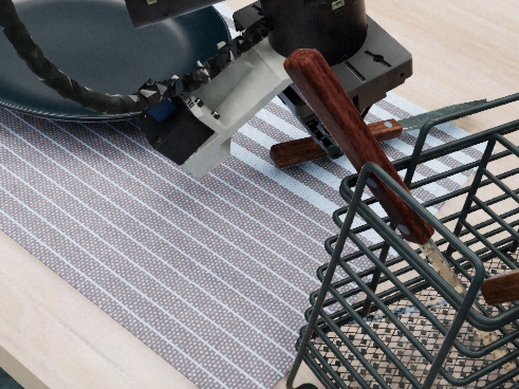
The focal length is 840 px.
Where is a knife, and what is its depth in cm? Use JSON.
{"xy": [320, 93], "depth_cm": 31.5}
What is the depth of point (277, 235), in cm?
49.2
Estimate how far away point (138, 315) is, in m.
0.43
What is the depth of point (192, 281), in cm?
45.4
